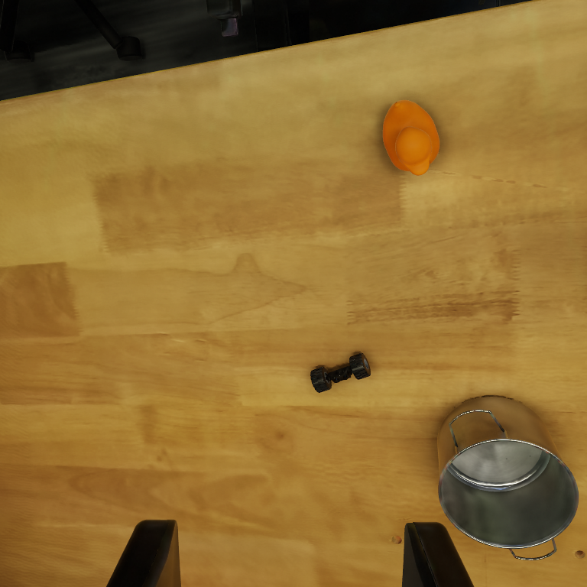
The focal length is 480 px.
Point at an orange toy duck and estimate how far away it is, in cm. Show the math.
Pixel: (412, 151)
Opposite edges: (383, 124), (438, 151)
Size in the image = √((438 - 383)² + (151 - 124)²) = 61 px
Physical size ≈ 4.3 cm
Depth = focal length × physical size / size in the image = 480 × 4.3 / 61 = 33.8 cm
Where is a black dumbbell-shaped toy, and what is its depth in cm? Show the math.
Pixel: (322, 376)
Opposite edges: (311, 383), (368, 363)
Size in the image = √((368 - 311)² + (383 - 363)²) = 60 px
Physical size ≈ 5.1 cm
Depth = focal length × physical size / size in the image = 480 × 5.1 / 60 = 40.8 cm
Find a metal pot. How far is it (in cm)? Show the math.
Pixel: (505, 507)
Opposite edges: (473, 539), (536, 413)
Size in the image = √((536 - 473)² + (539 - 413)²) = 141 px
Physical size ≈ 10.9 cm
Depth = focal length × physical size / size in the image = 480 × 10.9 / 141 = 37.1 cm
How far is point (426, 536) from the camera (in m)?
0.085
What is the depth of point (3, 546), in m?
0.605
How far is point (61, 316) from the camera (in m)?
0.479
